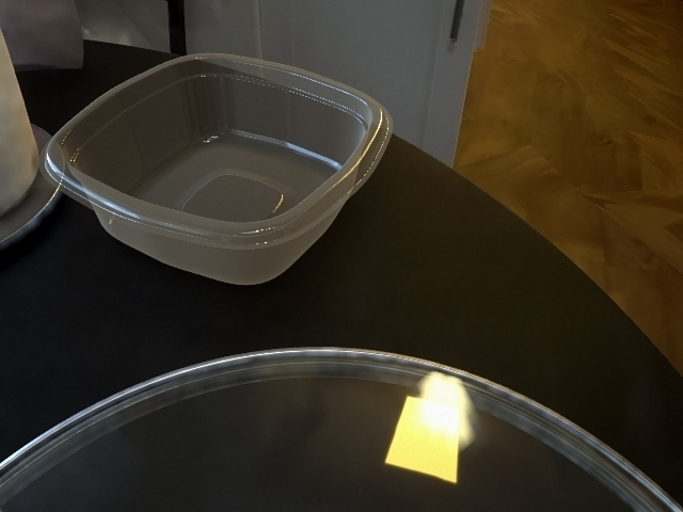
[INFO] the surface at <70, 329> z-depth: 331 millimeters.
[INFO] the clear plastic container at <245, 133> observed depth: 457 millimeters.
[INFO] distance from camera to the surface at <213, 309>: 343 millimeters.
